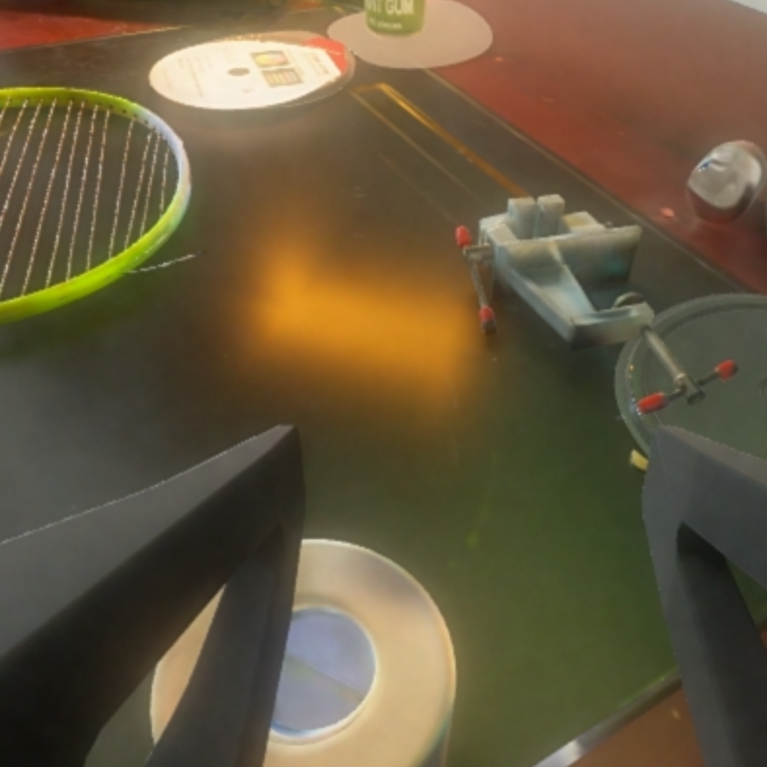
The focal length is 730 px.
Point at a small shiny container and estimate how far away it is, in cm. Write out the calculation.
Pixel: (725, 183)
Endpoints: (699, 216), (757, 146)
Apparent size = √((757 - 699)² + (216 - 146)²) = 91 px
Real size ≈ 4.7 cm
Distance from the camera = focal length · real size / apparent size = 730 · 4.7 / 91 = 37.7 cm
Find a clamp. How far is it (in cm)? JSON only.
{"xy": [579, 248], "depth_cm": 32.4}
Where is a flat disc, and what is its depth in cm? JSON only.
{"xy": [442, 30], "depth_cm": 59.2}
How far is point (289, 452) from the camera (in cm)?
9.4
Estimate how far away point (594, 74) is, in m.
0.54
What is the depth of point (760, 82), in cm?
53.9
